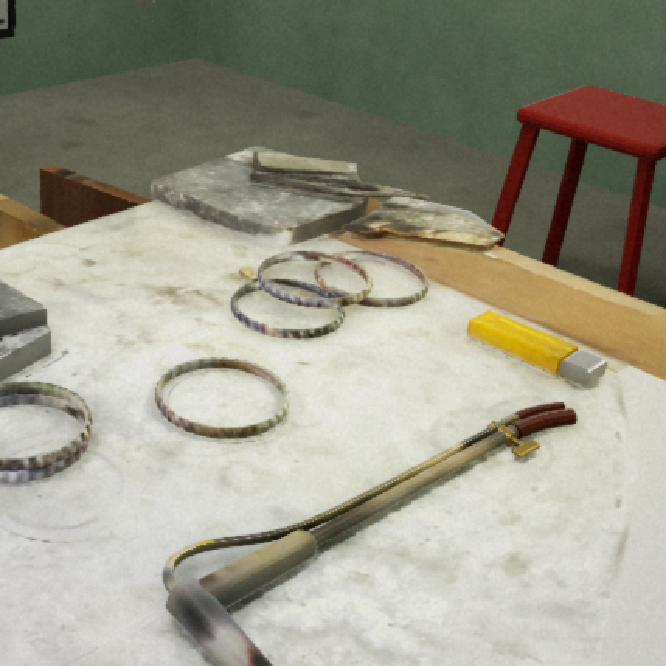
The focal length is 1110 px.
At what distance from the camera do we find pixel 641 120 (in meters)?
2.156

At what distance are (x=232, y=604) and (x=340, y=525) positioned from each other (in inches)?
2.35

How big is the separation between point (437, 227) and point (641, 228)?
145.9 cm

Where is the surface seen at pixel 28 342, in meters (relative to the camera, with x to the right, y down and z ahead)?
(-0.148, 0.005, 0.533)

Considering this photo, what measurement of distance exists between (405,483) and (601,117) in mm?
1814

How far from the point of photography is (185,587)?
393 millimetres

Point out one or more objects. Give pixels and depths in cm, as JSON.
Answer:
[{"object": "metal blowtorch", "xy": [225, 582], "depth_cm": 40.0}, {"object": "yellow lighter", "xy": [544, 356], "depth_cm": 58.0}]

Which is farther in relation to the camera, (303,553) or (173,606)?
(303,553)

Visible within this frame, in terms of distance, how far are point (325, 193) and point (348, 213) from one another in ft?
0.079

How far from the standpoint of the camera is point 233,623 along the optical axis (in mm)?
383

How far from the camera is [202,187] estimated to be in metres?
0.735

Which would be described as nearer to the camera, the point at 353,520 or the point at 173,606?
the point at 173,606

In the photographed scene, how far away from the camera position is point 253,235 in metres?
0.691

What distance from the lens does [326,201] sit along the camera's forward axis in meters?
0.733

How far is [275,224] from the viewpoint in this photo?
27.18 inches

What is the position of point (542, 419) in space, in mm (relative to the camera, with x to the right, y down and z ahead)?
(99, 41, 531)

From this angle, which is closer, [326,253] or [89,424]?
[89,424]

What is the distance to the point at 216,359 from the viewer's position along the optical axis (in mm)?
552
